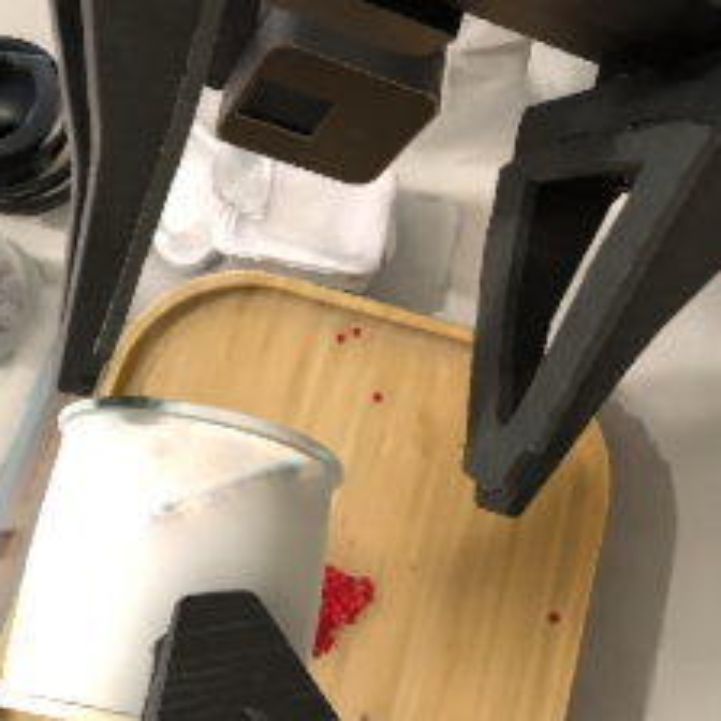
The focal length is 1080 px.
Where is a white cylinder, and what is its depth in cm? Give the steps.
Pixel: (127, 465)
Endpoints: (32, 541), (321, 599)
Span in the image = sqrt((321 - 32)**2 + (599 - 541)**2) = 295 px
Actual span ~ 4.5 cm
Distance from the camera = focal length * actual span / span in the image = 1080 * 4.5 / 295 = 16.5 cm
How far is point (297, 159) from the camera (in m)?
0.25
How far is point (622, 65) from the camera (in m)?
0.18
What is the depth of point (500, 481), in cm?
17.0
